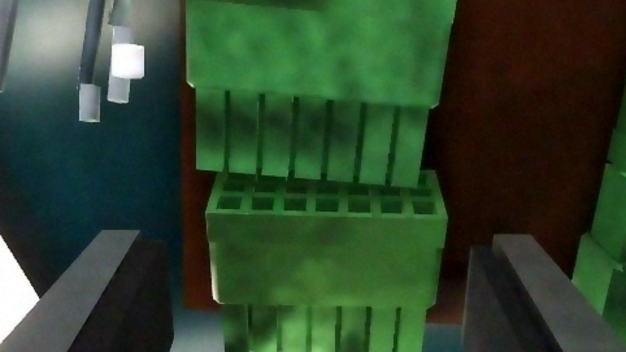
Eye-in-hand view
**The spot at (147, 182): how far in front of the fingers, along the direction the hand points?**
3 cm

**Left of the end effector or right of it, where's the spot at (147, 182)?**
left

